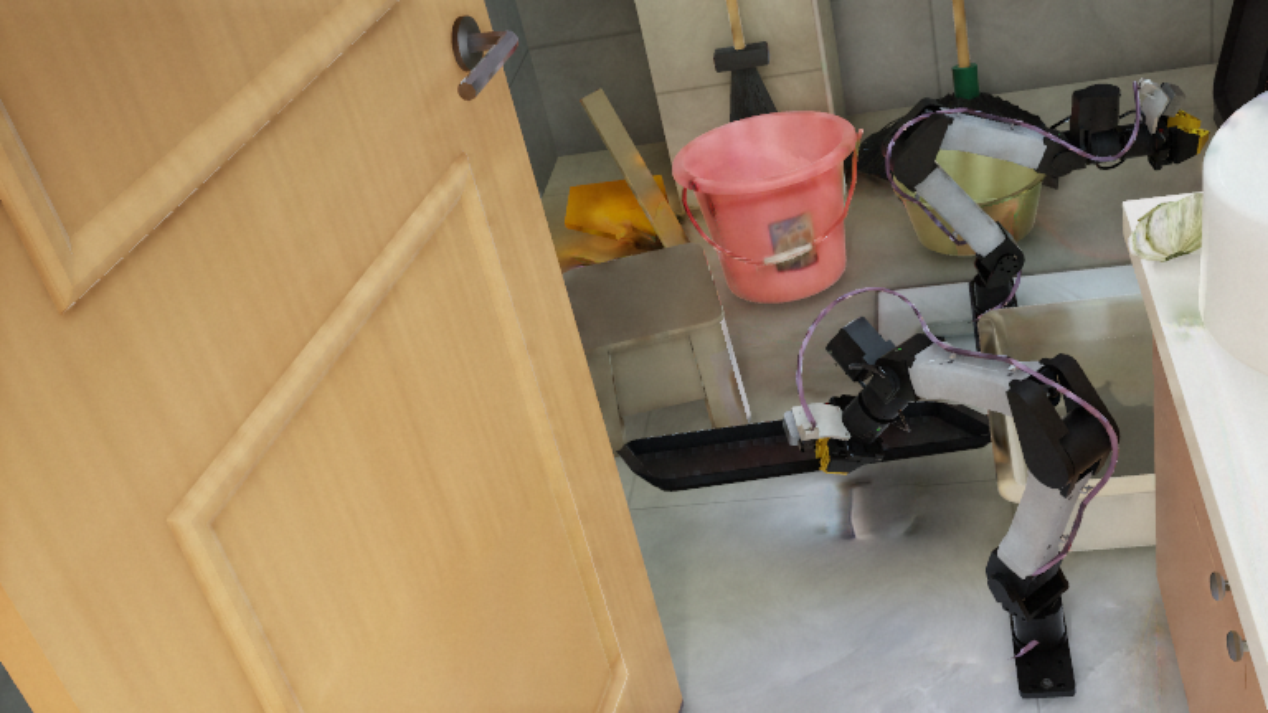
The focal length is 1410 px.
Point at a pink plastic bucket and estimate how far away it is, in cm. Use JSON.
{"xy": [799, 240], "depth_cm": 263.3}
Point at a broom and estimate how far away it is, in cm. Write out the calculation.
Pixel: (750, 88)
Edges: (714, 64), (769, 53)
Size in the image = sqrt((769 - 714)^2 + (64 - 53)^2) = 56 px
Actual size ≈ 11.1 cm
Depth = focal length * actual size / size in the image = 1410 * 11.1 / 56 = 279.5 cm
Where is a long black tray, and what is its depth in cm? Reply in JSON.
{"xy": [771, 453], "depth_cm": 208.1}
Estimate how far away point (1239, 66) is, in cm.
288.7
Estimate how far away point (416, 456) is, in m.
1.238
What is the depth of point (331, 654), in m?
1.105
